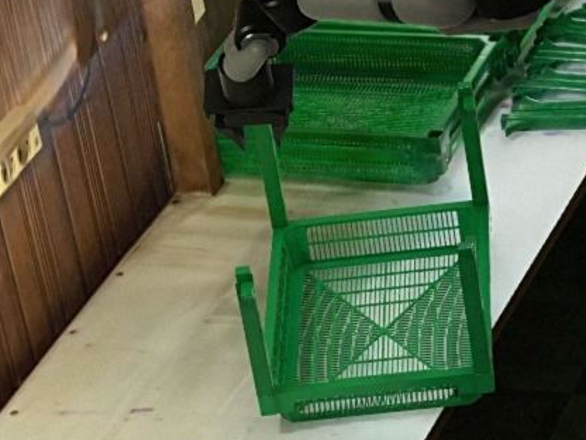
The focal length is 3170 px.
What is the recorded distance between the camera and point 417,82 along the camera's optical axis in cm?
414.0

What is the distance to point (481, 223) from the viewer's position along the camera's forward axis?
376.3 cm

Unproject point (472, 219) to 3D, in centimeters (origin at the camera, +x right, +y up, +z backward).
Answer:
(21.5, 0.1, -380.2)

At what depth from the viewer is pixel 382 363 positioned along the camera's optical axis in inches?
143.13

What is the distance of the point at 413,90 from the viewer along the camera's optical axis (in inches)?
164.38

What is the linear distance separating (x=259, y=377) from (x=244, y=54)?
14.06 inches

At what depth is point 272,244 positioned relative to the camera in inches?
149.45

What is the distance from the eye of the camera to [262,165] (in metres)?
3.782

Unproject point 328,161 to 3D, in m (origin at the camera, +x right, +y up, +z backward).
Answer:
(0.045, 0.074, -3.996)

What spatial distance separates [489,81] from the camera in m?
4.070

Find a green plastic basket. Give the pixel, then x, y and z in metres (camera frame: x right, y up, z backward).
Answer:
(282, 332), at (-0.012, -0.130, -3.688)

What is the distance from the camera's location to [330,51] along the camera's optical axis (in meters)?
4.195

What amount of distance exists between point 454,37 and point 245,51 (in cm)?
66.2

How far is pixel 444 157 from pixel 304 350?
37.3 centimetres
